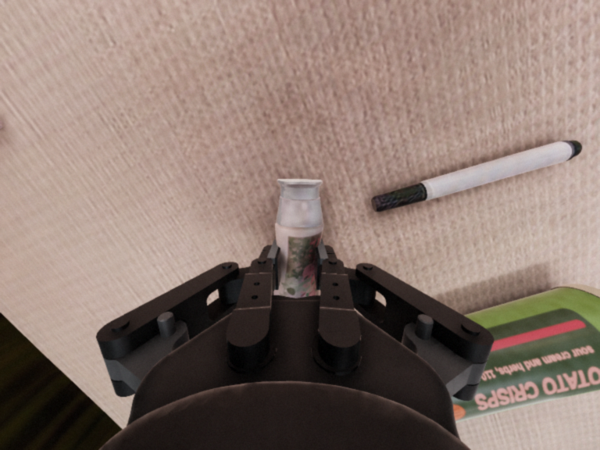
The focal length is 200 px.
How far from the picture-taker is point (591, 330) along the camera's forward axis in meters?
0.14

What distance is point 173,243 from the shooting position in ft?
0.60

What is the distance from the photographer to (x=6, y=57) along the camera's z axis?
144mm

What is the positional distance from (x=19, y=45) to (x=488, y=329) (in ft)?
1.32

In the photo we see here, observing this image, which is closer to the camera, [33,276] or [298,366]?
[298,366]

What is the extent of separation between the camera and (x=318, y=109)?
0.492ft

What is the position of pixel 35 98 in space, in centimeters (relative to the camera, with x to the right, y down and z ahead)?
(-19.8, -9.5, 15.1)

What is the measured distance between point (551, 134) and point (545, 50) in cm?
5.8

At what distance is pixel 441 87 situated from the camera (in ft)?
0.47

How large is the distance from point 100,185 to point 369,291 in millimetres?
223

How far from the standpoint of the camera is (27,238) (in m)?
0.18

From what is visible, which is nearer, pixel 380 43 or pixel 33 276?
pixel 380 43

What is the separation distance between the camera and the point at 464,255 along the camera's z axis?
181mm

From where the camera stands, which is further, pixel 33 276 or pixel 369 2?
pixel 33 276

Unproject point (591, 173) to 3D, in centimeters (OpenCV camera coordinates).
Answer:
(23.1, -4.1, 16.0)

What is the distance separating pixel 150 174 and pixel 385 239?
0.675 feet

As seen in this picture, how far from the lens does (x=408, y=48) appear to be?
5.46 inches

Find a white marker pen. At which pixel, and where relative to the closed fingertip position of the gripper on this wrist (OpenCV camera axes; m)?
(532, 159), offset (0.165, -0.068, -0.012)
